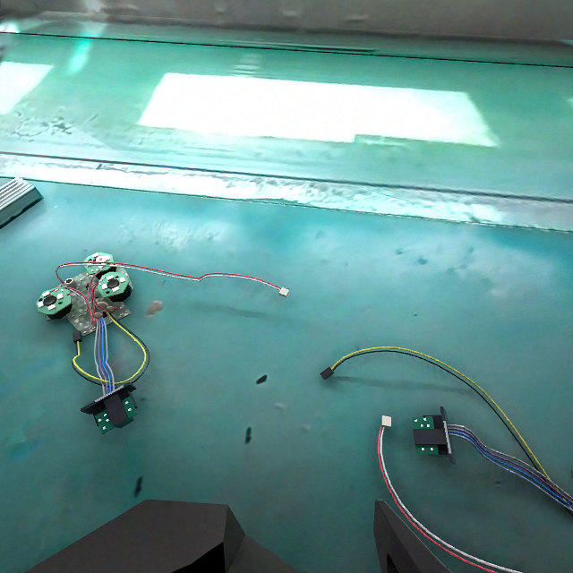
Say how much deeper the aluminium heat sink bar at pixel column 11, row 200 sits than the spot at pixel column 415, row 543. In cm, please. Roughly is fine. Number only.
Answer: 17
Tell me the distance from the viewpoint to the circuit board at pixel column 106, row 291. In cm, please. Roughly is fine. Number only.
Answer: 21
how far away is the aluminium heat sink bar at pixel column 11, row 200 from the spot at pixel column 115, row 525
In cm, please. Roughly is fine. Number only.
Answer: 33
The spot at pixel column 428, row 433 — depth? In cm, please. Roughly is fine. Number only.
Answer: 15
